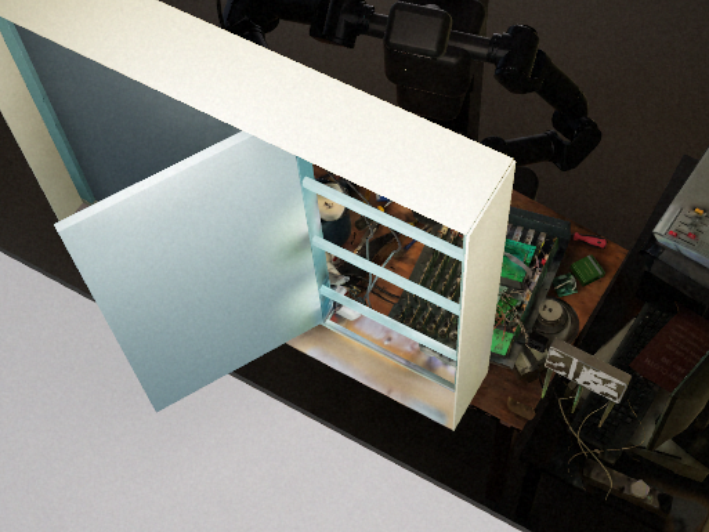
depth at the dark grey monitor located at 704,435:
3.05 meters
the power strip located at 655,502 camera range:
3.01 meters
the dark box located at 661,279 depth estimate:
3.21 meters
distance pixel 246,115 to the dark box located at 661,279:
1.59 meters
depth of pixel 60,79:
2.55 meters
